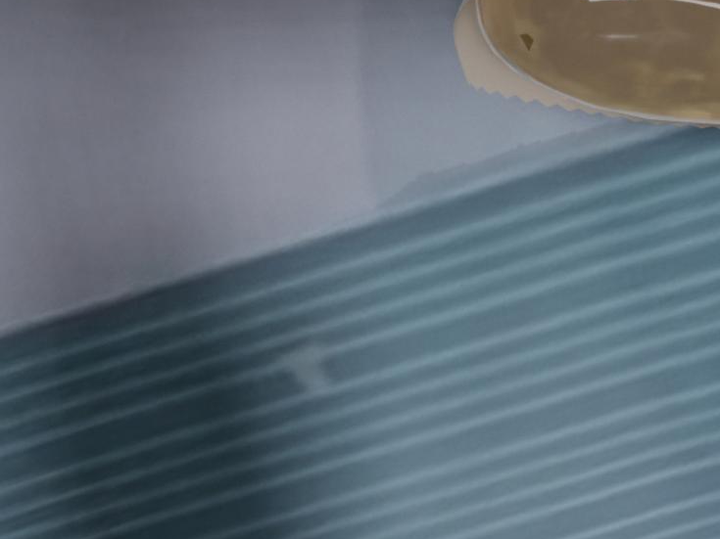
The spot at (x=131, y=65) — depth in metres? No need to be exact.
0.20m
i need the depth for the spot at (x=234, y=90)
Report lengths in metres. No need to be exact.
0.21m
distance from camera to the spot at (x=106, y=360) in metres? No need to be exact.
0.22m
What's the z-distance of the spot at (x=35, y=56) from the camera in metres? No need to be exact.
0.20m
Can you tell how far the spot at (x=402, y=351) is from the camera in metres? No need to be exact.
0.22m
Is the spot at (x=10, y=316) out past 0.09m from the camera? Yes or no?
yes
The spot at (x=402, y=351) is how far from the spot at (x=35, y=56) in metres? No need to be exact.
0.07m
